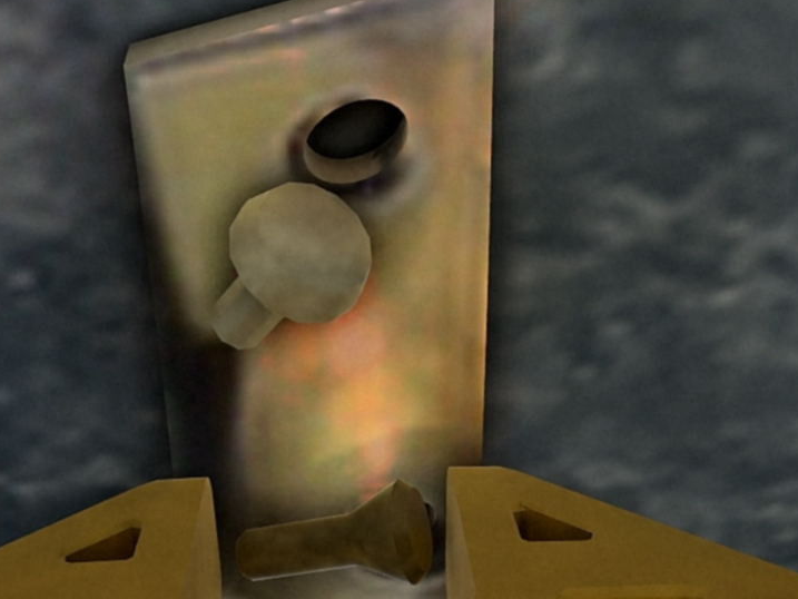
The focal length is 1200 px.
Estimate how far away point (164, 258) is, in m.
0.094
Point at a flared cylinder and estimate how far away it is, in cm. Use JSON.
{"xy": [393, 548], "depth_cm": 9.0}
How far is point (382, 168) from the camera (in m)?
0.090
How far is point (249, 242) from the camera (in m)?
0.083
